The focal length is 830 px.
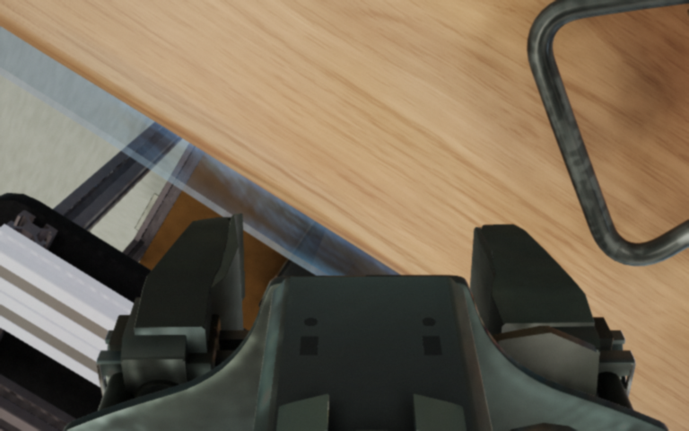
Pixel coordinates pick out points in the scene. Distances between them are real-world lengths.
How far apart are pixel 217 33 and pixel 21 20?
0.082 metres

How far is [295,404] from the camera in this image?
98 mm

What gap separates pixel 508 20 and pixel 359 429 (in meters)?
0.239

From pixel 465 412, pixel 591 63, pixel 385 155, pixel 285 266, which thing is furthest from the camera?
pixel 285 266

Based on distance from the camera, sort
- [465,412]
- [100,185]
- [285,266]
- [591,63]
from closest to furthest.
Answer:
1. [465,412]
2. [591,63]
3. [100,185]
4. [285,266]

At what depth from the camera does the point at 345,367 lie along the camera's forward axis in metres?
0.105

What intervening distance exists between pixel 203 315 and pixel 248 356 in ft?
0.076

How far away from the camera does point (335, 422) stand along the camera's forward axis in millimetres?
97

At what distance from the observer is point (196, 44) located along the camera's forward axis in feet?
1.076

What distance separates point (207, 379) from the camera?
132mm

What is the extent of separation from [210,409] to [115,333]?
1.26 inches

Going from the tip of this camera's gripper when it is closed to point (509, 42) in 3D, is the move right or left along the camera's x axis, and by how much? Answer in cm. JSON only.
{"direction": "right", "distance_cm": 5.8}

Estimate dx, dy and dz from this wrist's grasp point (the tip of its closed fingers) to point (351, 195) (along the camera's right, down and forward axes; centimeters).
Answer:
(-0.1, -1.8, 14.8)

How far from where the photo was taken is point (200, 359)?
0.148 metres

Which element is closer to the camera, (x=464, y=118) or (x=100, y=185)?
(x=464, y=118)

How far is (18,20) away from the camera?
335 millimetres

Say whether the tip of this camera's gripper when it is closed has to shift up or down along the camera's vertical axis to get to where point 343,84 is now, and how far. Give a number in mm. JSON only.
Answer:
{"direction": "up", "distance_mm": 60}

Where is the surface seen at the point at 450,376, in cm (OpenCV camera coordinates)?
(1.3, 2.0, 10.4)

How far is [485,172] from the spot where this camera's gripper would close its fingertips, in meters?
0.147

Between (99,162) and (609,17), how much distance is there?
91.6 centimetres

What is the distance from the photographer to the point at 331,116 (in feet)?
1.088

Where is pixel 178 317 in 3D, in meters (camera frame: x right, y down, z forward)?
(-0.030, 0.018, 0.150)

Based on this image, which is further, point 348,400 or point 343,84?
point 343,84

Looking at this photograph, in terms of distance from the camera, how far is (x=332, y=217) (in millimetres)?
350

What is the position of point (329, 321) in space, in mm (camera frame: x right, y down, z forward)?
(-2, 14, 114)

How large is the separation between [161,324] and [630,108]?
8.83 inches
